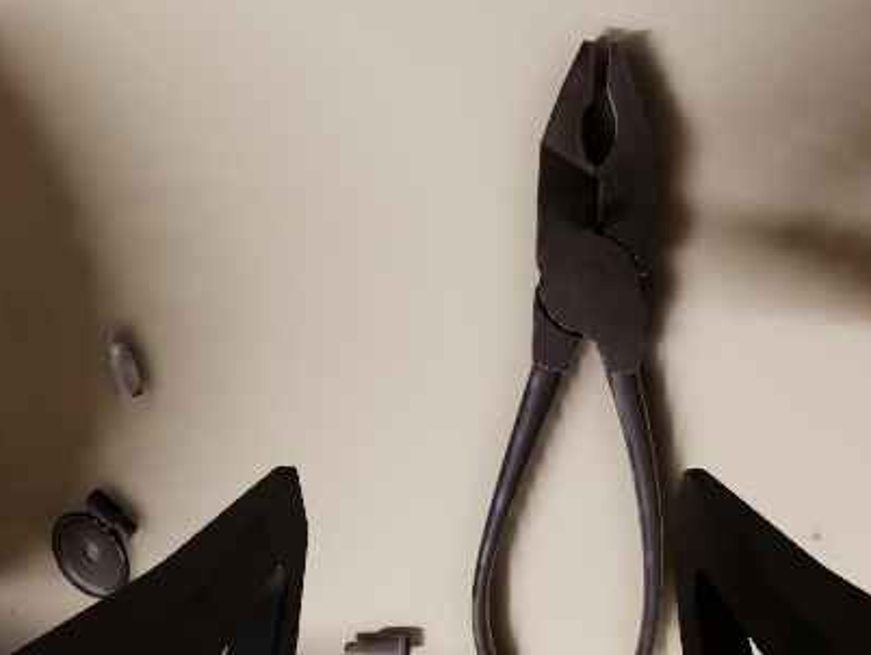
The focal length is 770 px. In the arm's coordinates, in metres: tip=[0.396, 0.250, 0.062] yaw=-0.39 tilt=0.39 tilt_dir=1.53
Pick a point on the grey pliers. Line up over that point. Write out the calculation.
Grey pliers: pixel (605, 254)
Spot straight below the gripper: (529, 384)
Gap right in the picture ~ 0.017 m
Gap up in the picture ~ 0.030 m
Picture right, in the arm's axes = (cos(yaw), sin(yaw)) = (cos(-0.39), sin(-0.39)) = (0.925, -0.380)
Picture up, in the arm's axes = (-sin(yaw), cos(yaw)) = (0.380, 0.925)
Move = gap right * picture right + gap up * picture up = 0.017 * (0.925, -0.380) + 0.030 * (0.380, 0.925) = (0.027, 0.021) m
Goal = tip + move = (0.396, 0.250) + (0.027, 0.021) = (0.423, 0.271) m
Length of the move = sqrt(0.027**2 + 0.021**2) = 0.034 m
Lined up before the move (within 0.02 m)? 0.034 >= 0.02, so no
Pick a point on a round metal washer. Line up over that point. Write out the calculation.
Round metal washer: pixel (118, 567)
Spot straight below the gripper: (529, 384)
Gap right in the picture ~ -0.127 m
Gap up in the picture ~ -0.069 m
Picture right, in the arm's axes = (cos(yaw), sin(yaw)) = (cos(-0.39), sin(-0.39)) = (0.925, -0.380)
Picture up, in the arm's axes = (-sin(yaw), cos(yaw)) = (0.380, 0.925)
Move = gap right * picture right + gap up * picture up = -0.127 * (0.925, -0.380) + (-0.069) * (0.380, 0.925) = (-0.144, -0.016) m
Goal = tip + move = (0.396, 0.250) + (-0.144, -0.016) = (0.252, 0.234) m
Length of the move = sqrt((-0.144)**2 + (-0.016)**2) = 0.145 m
Lined up before the move (within 0.02 m)? 0.145 >= 0.02, so no
